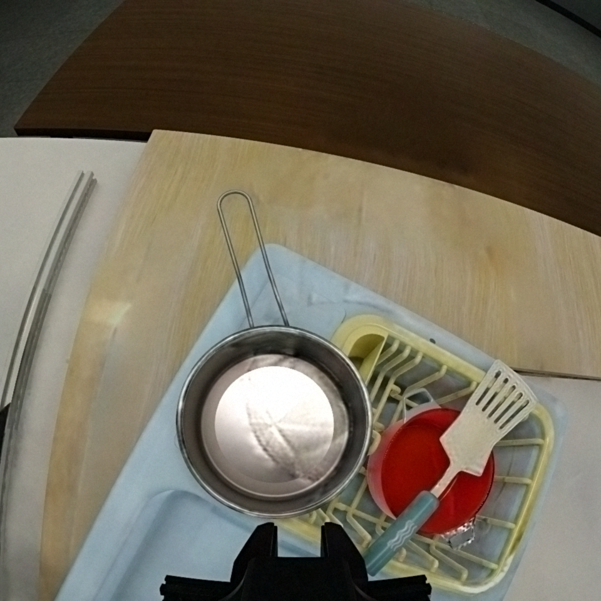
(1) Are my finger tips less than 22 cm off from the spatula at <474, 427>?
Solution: Yes
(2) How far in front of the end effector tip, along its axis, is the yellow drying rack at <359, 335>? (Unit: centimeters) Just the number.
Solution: 8
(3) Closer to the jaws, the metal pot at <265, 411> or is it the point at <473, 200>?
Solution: metal pot
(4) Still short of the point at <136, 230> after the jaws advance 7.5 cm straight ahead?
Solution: Yes
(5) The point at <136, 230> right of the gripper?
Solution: No
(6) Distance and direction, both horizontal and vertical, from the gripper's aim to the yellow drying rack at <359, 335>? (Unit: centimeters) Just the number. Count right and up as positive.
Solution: (+4, +10)
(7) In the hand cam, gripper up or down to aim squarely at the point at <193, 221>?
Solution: up
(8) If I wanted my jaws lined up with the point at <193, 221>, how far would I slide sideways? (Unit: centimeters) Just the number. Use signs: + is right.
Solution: -10
